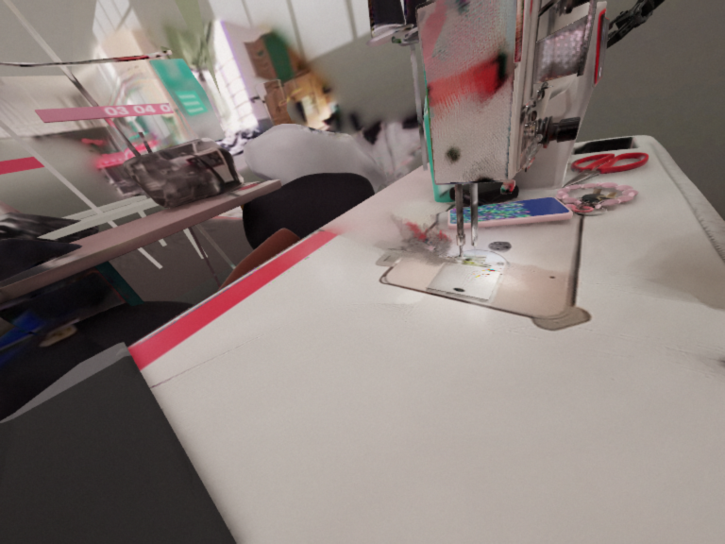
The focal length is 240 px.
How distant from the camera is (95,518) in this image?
140 mm

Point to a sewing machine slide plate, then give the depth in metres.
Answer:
(474, 280), 0.254 metres

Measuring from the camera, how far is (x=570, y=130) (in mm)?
196

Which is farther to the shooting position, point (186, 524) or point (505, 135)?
point (505, 135)

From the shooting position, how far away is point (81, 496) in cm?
15.2

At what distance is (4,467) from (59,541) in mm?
110

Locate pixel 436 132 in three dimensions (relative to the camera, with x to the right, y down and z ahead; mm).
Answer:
(63, -119, 207)

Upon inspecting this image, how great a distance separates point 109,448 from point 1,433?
4.95 inches

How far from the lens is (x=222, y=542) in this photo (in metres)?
0.12

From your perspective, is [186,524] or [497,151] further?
[497,151]

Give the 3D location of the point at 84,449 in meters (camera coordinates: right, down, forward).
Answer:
(-0.207, 0.132, 0.181)

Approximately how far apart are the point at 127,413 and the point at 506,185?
40.4 centimetres

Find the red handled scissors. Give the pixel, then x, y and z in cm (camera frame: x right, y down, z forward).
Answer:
(581, 171), at (39.2, -18.0, 43.4)

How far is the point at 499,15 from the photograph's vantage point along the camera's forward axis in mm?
150

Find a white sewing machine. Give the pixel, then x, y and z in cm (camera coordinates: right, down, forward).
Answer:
(496, 59), at (8.9, -14.1, 16.1)

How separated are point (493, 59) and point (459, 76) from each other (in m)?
0.02

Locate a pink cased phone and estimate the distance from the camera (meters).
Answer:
(520, 209), 0.352 meters

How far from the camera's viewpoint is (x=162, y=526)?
131mm

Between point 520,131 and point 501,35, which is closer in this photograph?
point 501,35

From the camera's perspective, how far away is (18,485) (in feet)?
0.54

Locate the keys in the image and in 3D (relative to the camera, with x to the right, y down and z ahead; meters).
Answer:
(598, 197), at (0.324, -0.102, 0.333)

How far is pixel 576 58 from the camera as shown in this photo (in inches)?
6.45
